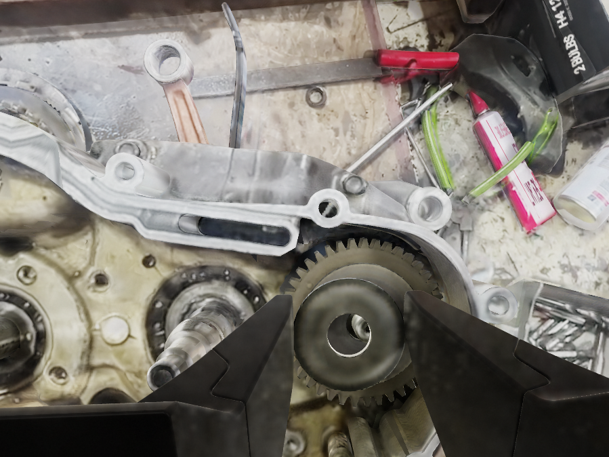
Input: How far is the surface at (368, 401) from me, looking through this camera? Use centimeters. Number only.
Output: 15.2
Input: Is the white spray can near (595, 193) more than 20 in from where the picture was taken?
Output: No.
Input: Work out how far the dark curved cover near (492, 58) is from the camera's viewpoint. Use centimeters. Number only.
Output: 34.9
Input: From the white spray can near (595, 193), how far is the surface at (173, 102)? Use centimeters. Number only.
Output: 32.8
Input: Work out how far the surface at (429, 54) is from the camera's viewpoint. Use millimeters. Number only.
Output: 355
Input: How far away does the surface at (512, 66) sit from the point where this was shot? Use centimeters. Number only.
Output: 34.6
